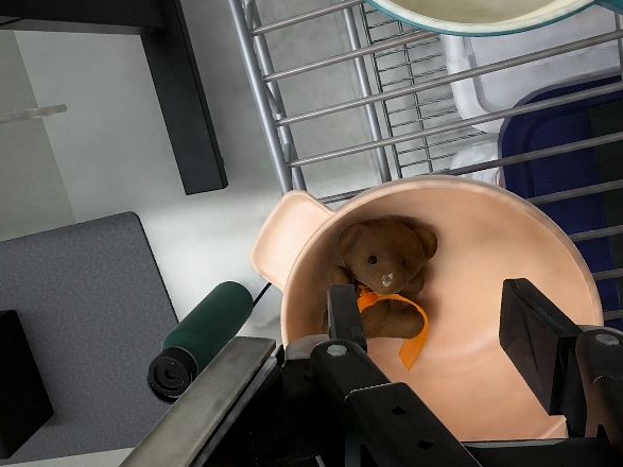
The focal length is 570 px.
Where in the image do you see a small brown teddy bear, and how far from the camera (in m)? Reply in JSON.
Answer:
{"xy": [388, 276], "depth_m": 0.229}

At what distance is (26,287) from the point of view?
1211 millimetres

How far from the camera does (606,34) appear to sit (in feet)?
0.729

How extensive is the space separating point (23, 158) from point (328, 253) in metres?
1.059

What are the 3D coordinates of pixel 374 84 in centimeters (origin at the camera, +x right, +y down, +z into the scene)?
(10.5, -25.0, 95.6)

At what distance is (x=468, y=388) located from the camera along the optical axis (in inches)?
10.25

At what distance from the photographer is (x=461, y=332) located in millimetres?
267

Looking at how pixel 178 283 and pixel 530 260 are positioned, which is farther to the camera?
pixel 178 283

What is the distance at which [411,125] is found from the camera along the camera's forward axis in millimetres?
965

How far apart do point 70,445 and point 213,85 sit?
90.9 centimetres

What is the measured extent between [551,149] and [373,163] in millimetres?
763

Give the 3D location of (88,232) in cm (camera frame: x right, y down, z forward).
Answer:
(-44.7, -0.1, 114.1)

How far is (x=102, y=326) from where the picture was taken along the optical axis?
1.205m

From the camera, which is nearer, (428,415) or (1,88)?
(428,415)

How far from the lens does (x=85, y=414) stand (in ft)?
4.230

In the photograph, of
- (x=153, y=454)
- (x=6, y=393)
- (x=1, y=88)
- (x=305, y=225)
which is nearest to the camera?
(x=153, y=454)

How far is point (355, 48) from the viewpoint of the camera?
0.801 feet

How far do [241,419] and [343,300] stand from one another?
0.055 metres
